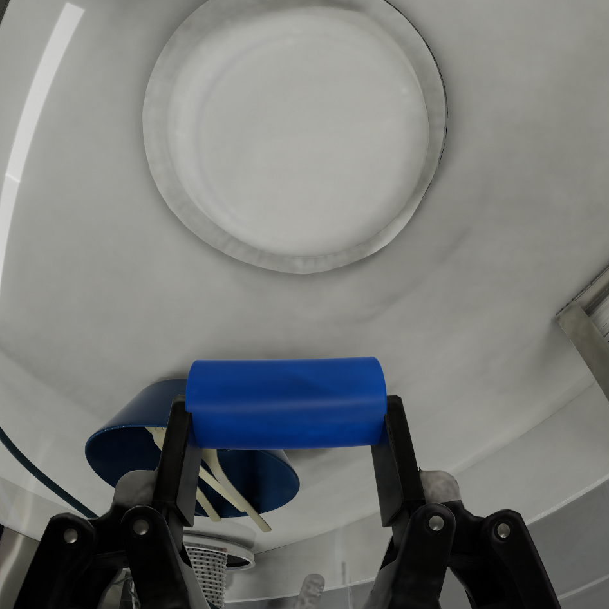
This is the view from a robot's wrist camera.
the blue cylinder at (258, 406) to pixel (597, 300) dist (m): 0.275
camera proximity pixel (364, 150) vs pixel (328, 365): pixel (328, 365)
measured distance pixel (166, 381) to pixel (427, 514) (m): 0.238
larger camera distance pixel (268, 13) or pixel (166, 381): pixel (166, 381)
